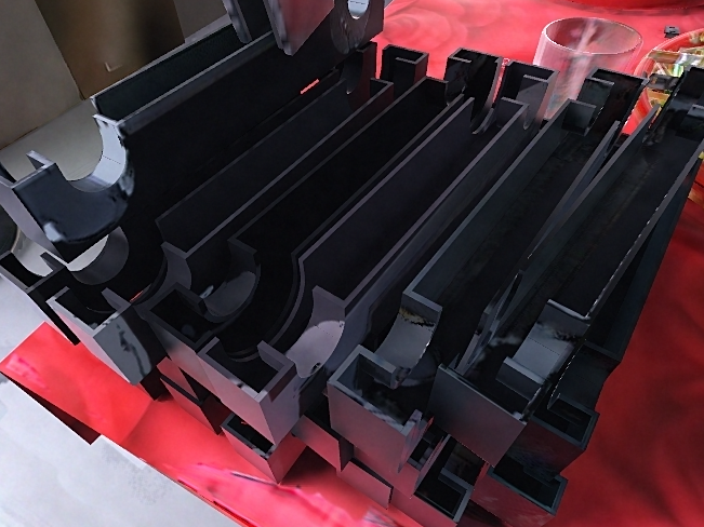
Q1. Quick sanity check: the black channeled rack seen at (193, 93) more than 0.07 metres out from the camera?
A1. Yes.

Q2. Give me the depth of the spot at pixel (292, 177). A rough figure will do.
A2. Around 0.17 metres.

Q3. Distance from camera: which is greater, the spot at pixel (401, 438) or the spot at pixel (592, 109)?
A3. The spot at pixel (592, 109).

Q4. Determine whether the spot at pixel (465, 276) is located at a distance greater than 0.069 metres from the camera.
A4. Yes.

